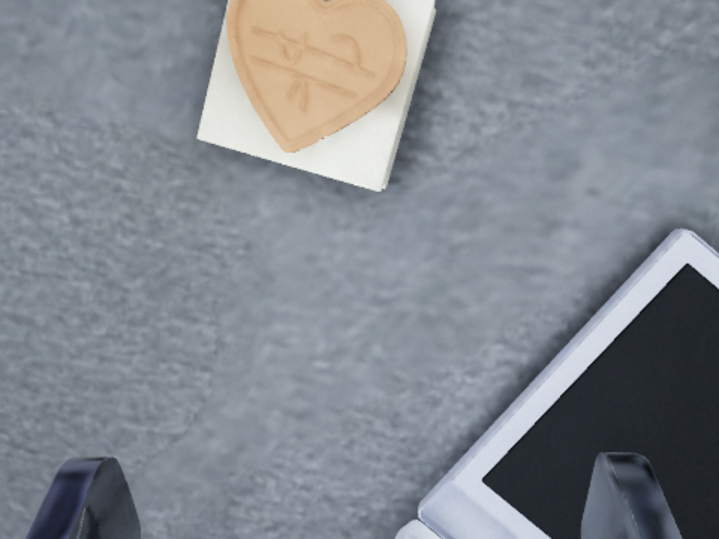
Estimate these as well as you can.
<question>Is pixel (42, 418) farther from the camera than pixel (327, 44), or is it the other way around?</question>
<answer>From the camera's viewpoint, the farther of pixel (42, 418) and pixel (327, 44) is pixel (42, 418).</answer>
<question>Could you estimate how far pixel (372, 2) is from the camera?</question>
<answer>Pixel (372, 2) has a depth from the camera of 17.0 centimetres.</answer>
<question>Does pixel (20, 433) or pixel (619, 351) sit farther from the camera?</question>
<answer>Of the pair pixel (20, 433) and pixel (619, 351), the one farther out is pixel (20, 433).</answer>
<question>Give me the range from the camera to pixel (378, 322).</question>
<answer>From where the picture was taken, pixel (378, 322) is about 20.7 centimetres away.</answer>
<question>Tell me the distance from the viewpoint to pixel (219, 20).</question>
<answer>The range from the camera to pixel (219, 20) is 19.8 centimetres.</answer>
